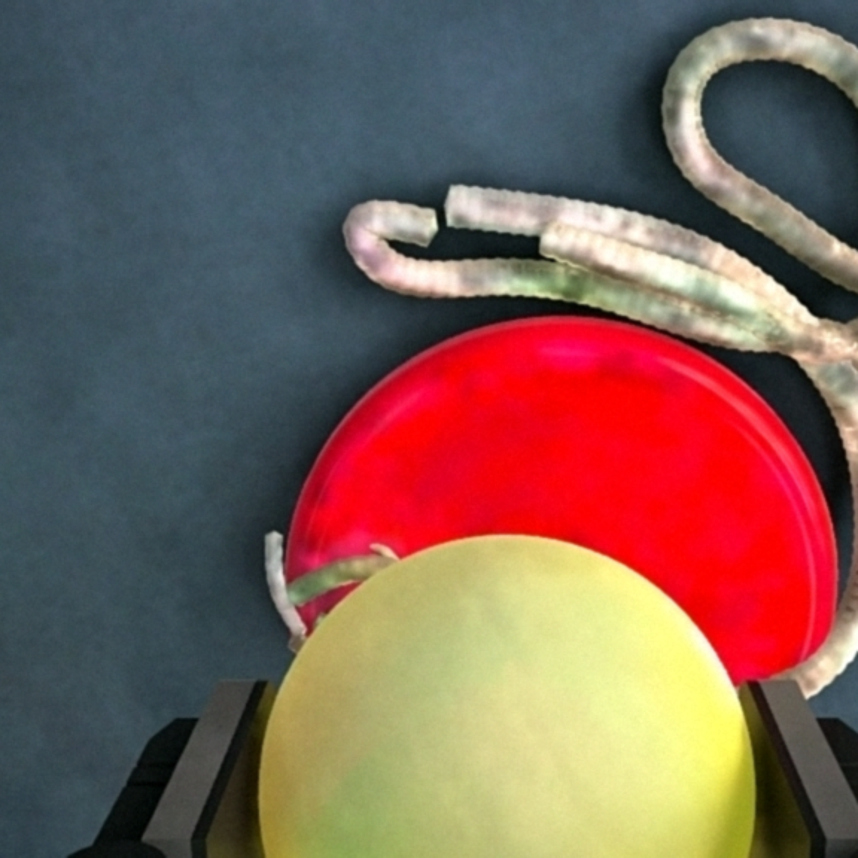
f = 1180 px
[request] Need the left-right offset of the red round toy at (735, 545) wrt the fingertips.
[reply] right: 3.9 centimetres
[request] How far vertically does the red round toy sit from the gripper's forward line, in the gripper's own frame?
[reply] up: 0.9 centimetres
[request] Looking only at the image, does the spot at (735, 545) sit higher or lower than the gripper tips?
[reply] higher
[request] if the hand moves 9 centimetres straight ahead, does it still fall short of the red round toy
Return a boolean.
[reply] false
